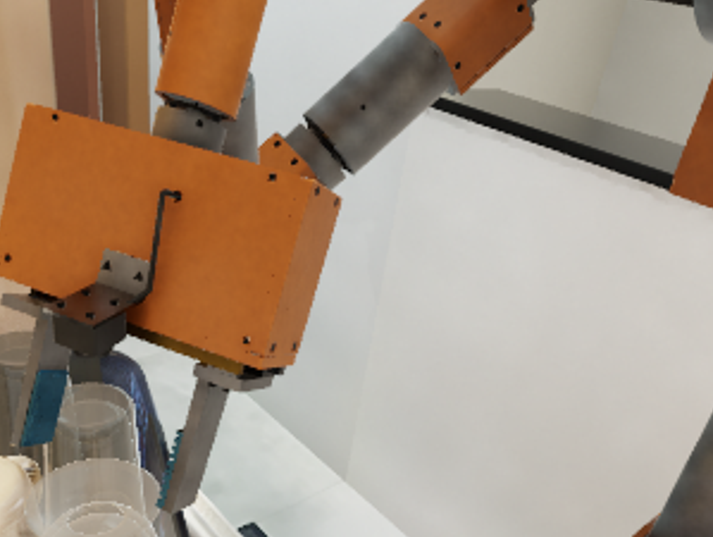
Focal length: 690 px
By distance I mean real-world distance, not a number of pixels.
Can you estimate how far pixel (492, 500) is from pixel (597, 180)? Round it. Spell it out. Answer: Seventy-one centimetres
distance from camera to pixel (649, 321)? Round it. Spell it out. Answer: One hundred fourteen centimetres
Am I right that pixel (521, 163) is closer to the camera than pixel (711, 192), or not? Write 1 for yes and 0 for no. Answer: 0
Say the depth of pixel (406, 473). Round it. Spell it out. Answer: One hundred sixty-five centimetres
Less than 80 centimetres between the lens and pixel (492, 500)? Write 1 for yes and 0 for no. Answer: 0
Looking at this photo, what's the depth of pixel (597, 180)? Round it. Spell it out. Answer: One hundred eighteen centimetres
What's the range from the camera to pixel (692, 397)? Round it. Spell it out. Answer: One hundred ten centimetres
